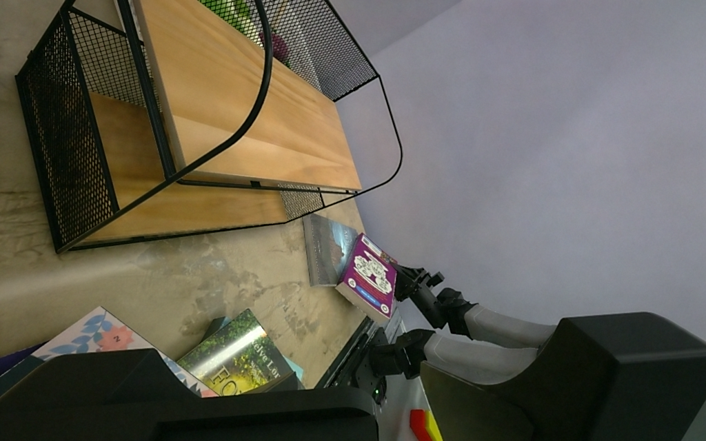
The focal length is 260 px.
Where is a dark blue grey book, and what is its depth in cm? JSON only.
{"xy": [319, 233], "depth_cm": 54.5}
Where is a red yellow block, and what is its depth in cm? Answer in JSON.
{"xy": [420, 413], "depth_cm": 68.9}
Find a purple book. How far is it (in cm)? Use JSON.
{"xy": [354, 282], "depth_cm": 54.6}
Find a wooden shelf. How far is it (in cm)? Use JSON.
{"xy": [242, 154], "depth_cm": 20.2}
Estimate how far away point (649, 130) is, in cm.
60.8
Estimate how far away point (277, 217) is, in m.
0.45
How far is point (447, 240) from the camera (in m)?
0.80
